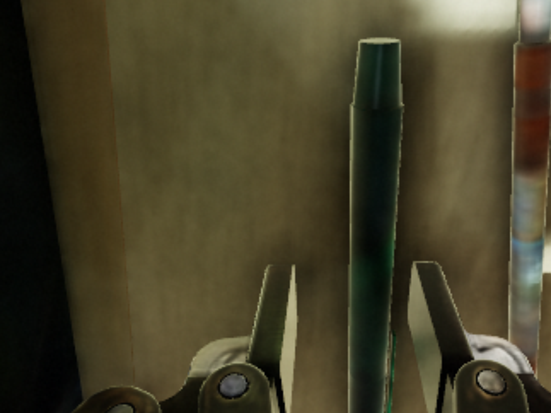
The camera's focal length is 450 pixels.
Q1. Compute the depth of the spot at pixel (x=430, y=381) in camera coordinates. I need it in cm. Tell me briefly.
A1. 9.5 cm, roughly.

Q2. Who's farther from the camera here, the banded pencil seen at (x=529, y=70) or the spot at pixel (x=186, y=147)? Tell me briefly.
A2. It's the spot at pixel (x=186, y=147).

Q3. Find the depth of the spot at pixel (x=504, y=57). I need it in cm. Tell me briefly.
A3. The camera is 9.7 cm from the spot at pixel (x=504, y=57).

